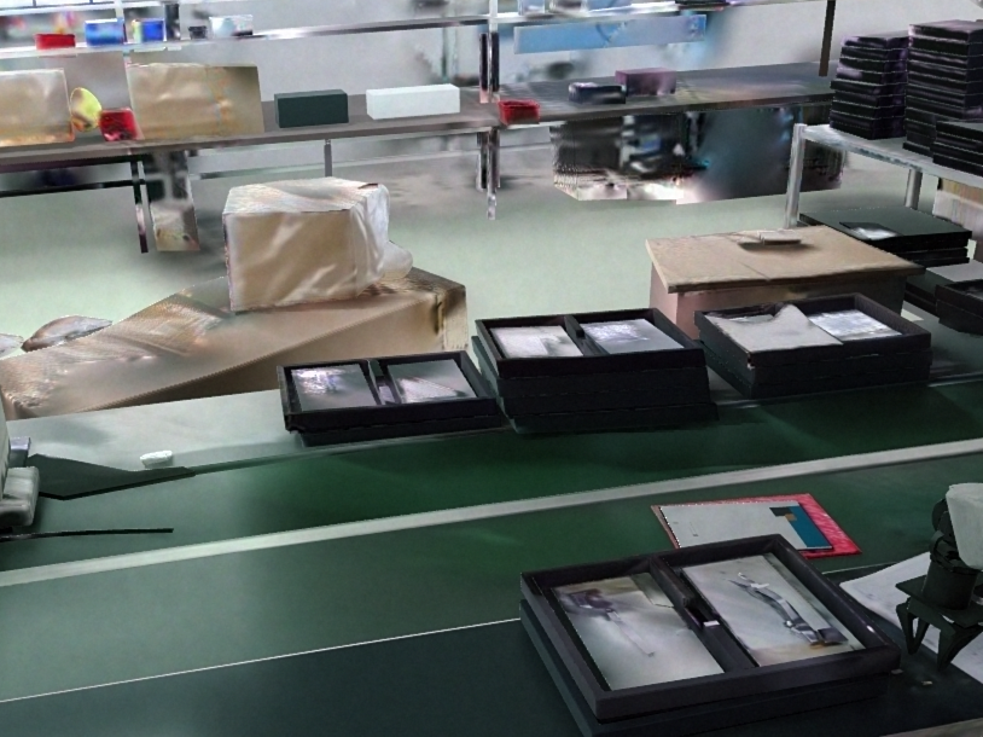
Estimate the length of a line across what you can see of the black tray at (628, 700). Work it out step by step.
Actual size ≈ 43.5 cm
Opposite edges: (555, 648), (851, 601)
Apparent size = √((851 − 555)² + (648 − 601)²) = 300 px
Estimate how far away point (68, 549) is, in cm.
187.3
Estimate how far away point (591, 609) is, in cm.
152.2
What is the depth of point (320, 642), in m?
1.59
